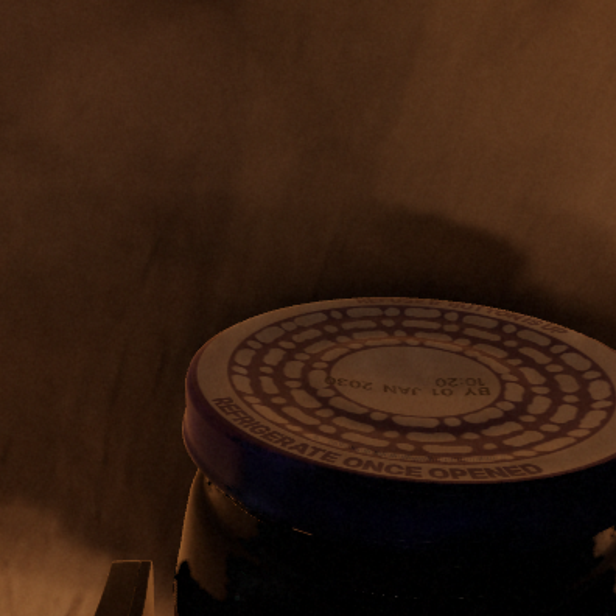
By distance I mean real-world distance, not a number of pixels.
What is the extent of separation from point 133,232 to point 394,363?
0.052 meters

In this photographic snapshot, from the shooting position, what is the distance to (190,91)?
14.5 centimetres

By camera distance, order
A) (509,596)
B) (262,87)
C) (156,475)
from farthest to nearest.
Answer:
(156,475) > (262,87) > (509,596)

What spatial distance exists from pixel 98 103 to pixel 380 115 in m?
0.046

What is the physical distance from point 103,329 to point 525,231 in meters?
0.077

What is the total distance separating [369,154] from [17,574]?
0.354 ft

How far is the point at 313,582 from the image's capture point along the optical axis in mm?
106

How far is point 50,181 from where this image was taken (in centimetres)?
14.6

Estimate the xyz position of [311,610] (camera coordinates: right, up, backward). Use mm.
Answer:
(1, -37, -105)

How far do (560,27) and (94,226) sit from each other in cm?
8.2

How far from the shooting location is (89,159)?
0.479ft

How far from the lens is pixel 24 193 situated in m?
0.146

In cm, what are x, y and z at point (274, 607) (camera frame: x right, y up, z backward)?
(-0.4, -3.8, -10.7)

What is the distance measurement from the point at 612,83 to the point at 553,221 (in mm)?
24

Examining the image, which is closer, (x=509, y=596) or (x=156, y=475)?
(x=509, y=596)

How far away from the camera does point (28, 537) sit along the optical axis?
0.168 meters

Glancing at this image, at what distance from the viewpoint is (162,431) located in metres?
0.164

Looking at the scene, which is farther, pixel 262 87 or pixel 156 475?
pixel 156 475

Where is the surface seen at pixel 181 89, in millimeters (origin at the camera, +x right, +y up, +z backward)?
(-21, 35, -144)

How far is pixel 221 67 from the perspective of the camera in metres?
0.144

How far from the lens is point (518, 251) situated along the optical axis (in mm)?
161

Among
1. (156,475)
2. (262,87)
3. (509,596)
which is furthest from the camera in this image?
(156,475)
